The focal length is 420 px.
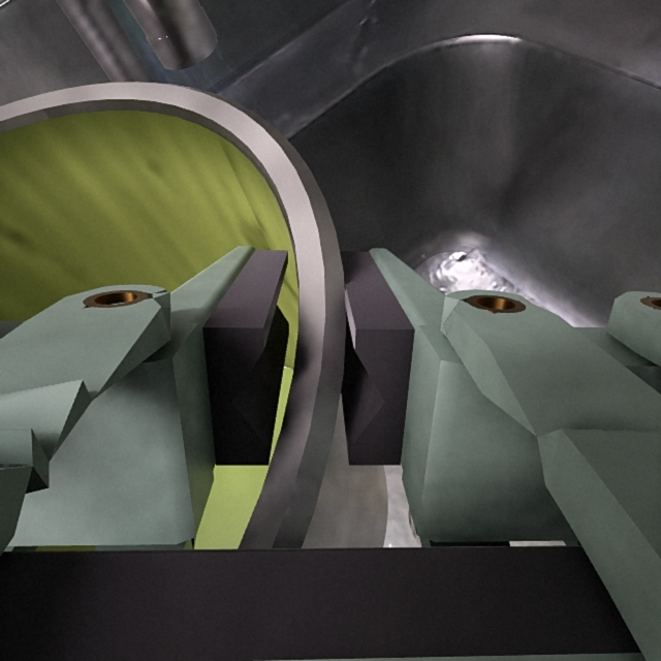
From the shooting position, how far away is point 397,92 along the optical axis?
1.198 feet

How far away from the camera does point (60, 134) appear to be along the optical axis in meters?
0.137

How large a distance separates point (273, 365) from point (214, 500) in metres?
0.192

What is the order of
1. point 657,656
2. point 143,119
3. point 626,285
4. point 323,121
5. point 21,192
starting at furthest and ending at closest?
point 626,285, point 323,121, point 21,192, point 143,119, point 657,656

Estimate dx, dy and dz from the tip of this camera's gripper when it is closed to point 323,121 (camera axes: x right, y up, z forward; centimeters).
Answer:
(-0.1, 16.4, 24.2)

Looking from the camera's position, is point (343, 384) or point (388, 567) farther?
point (343, 384)

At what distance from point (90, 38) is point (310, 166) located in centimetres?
17.2

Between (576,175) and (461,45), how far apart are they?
0.476 feet

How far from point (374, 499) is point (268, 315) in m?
0.123

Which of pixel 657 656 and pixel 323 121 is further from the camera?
pixel 323 121

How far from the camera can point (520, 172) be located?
405mm

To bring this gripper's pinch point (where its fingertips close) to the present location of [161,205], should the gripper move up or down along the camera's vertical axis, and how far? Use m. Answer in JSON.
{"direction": "up", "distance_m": 0.040}

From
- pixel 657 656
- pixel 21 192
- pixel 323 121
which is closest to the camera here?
pixel 657 656

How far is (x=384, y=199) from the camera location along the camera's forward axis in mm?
448

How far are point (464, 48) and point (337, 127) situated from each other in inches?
4.79

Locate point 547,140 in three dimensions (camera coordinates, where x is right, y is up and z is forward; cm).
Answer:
(18.6, 16.2, 35.6)

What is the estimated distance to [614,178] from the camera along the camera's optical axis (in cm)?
32.8

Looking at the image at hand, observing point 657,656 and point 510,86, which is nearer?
point 657,656

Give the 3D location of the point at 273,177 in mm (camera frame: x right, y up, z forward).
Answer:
(-12, 32, 88)

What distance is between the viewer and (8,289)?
0.572ft

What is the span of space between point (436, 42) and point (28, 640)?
42.3 cm

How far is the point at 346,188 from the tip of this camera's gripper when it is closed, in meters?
0.331

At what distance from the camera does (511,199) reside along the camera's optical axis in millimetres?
438

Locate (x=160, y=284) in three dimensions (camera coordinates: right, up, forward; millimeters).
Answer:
(-83, 22, 203)

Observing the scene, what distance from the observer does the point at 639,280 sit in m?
0.371

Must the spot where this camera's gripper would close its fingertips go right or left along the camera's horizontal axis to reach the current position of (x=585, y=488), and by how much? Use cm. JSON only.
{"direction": "right", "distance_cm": 1.7}

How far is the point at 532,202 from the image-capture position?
41.7 cm
